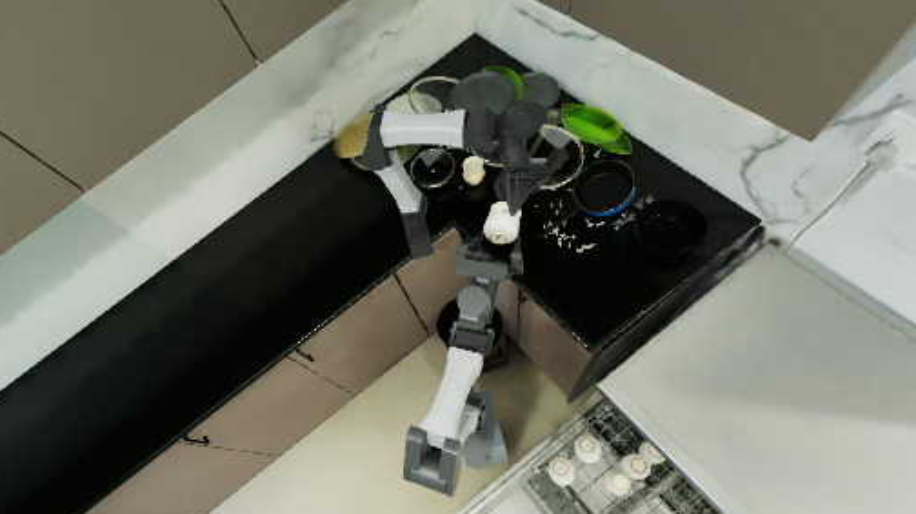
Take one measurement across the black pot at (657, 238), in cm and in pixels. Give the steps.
Actual size ≈ 14.9 cm
Opposite edges: (669, 200), (669, 255)
Apparent size = 255 − 200 = 55 px
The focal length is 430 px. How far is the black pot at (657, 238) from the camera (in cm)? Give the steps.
Distance = focal length × actual size / apparent size = 430 × 14.9 / 55 = 116.5 cm
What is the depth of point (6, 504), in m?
1.340
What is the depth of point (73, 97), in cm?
77.0
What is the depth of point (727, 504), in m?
0.915
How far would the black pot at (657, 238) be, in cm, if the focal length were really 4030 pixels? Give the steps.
Distance = focal length × actual size / apparent size = 4030 × 14.9 / 55 = 1091.8 cm
